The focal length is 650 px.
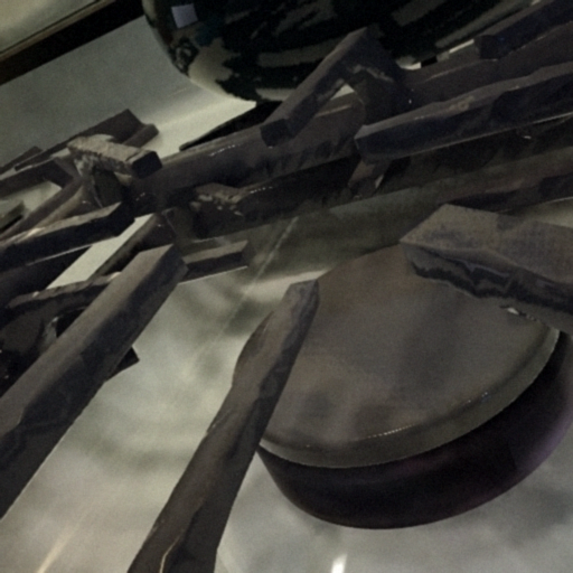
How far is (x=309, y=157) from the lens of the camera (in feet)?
0.66

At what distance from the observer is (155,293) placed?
0.266ft

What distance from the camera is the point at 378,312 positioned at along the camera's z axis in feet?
0.52

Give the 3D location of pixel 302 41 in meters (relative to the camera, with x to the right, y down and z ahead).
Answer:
(0.005, -0.080, 0.213)

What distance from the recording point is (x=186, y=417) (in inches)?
8.35

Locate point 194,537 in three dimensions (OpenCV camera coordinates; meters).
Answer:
(-0.012, 0.032, 0.082)

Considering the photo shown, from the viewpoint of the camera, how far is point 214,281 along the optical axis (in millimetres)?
281

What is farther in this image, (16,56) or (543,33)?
(16,56)

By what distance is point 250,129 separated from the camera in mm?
221

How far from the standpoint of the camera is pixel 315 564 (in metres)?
0.14

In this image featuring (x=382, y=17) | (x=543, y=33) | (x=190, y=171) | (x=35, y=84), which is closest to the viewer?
(x=543, y=33)

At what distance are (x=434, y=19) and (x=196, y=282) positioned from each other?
0.14m

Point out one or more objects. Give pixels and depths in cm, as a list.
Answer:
- stove grate (500, 75): 17.4 cm

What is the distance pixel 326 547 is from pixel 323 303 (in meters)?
0.06

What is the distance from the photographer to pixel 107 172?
8.92 inches

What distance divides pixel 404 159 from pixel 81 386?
0.18m

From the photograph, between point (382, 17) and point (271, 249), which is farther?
point (271, 249)

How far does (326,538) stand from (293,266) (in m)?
0.15
